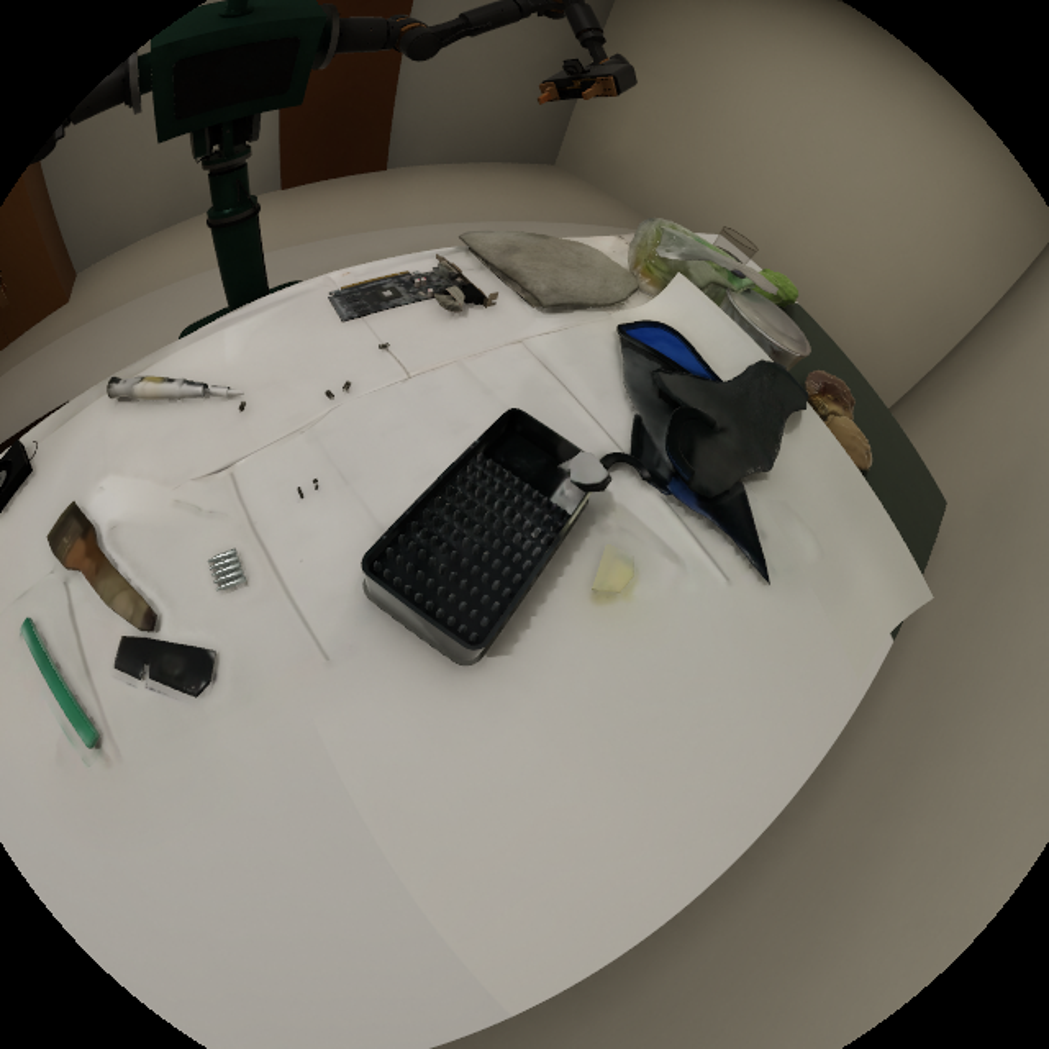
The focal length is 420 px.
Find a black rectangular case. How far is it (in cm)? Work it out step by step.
Position in the image: (426, 556)
Endpoints: (424, 490), (542, 573)
Size in pixels = √((542 - 424)² + (573 - 490)²) = 144 px
Real size ≈ 9.0 cm
Depth = focal length · real size / size in pixels = 420 · 9.0 / 144 = 26.2 cm
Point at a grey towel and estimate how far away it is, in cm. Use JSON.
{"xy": [540, 281], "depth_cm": 45.5}
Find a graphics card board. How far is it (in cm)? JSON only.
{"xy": [356, 302], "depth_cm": 39.1}
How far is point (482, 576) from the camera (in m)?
0.250
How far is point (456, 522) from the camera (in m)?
0.269
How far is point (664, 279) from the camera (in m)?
0.515
